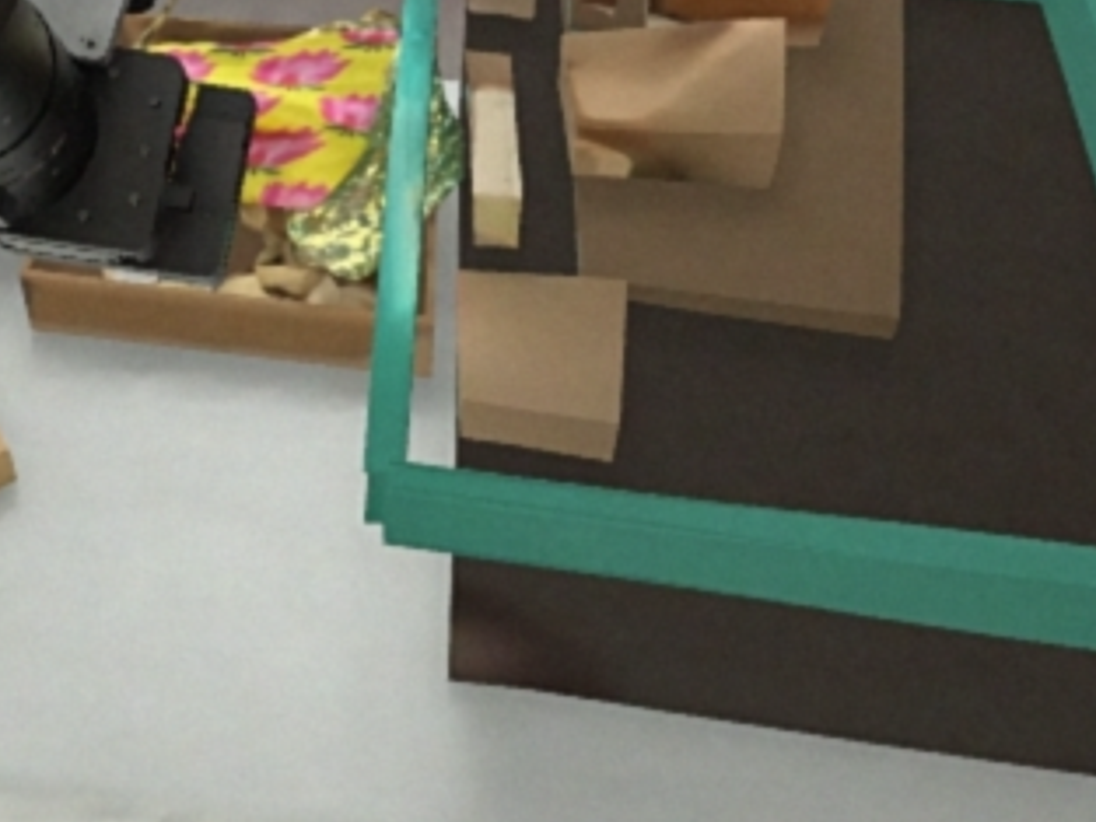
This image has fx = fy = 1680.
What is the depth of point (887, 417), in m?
0.759
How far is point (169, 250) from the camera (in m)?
0.527
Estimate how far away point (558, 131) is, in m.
0.878
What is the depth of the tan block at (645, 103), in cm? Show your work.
Physical size ≈ 10.7 cm
Edges: (560, 103), (783, 103)
Size in the image = 783 - 560 = 223 px
Depth = focal length × physical size / size in the image = 1680 × 10.7 / 223 = 80.6 cm
